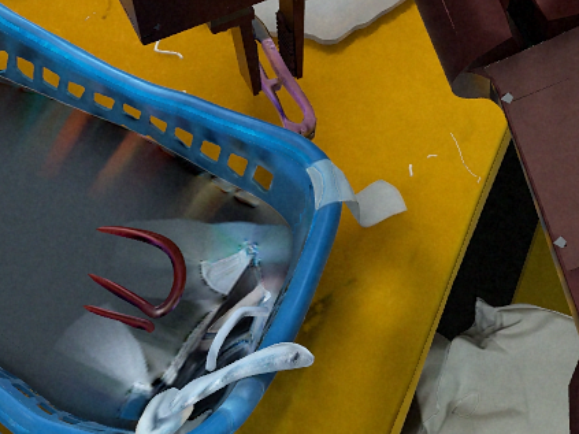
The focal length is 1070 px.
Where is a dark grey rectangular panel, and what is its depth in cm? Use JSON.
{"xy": [39, 175], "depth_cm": 63.3}
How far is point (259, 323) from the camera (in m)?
0.593
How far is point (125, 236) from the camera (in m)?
0.616
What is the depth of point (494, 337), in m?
0.871
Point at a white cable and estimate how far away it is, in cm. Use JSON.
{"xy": [238, 316], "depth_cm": 55.8}
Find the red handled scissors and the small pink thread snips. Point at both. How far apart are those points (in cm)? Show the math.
Red handled scissors: at (156, 241), depth ≈ 61.4 cm
Small pink thread snips: at (285, 75), depth ≈ 66.5 cm
Difference in the image plane ≈ 12.5 cm
Depth difference = 66.5 - 61.4 = 5.1 cm
Total distance = √(difference in the image plane² + depth difference²) = √(12.5² + 5.1²) = 13.5 cm
